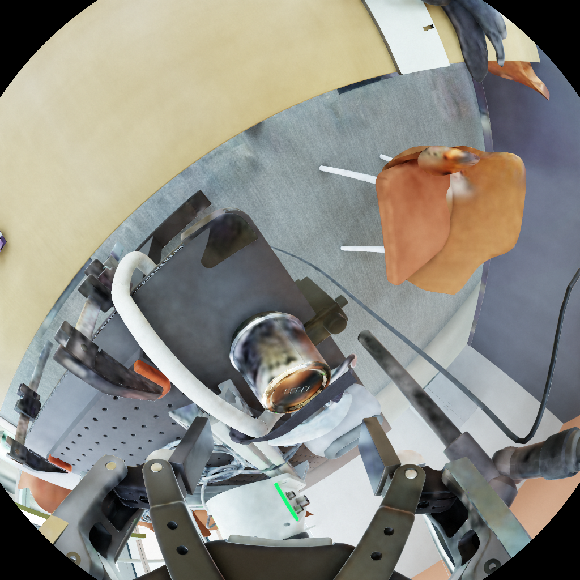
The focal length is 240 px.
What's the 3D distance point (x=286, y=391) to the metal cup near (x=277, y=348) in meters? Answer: Around 0.033 m.
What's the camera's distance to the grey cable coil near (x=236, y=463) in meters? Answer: The grey cable coil near (x=236, y=463) sits about 0.280 m away.
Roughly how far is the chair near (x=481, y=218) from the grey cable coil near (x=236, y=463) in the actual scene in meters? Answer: About 1.277 m apart.
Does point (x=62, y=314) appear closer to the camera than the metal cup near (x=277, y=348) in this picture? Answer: Nope.
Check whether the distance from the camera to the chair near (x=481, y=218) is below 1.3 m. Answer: Yep.
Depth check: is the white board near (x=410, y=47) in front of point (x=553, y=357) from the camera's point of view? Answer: Nope.
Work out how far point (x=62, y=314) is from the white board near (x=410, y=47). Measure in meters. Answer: 1.481 m
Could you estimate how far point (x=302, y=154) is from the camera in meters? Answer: About 0.973 m from the camera.
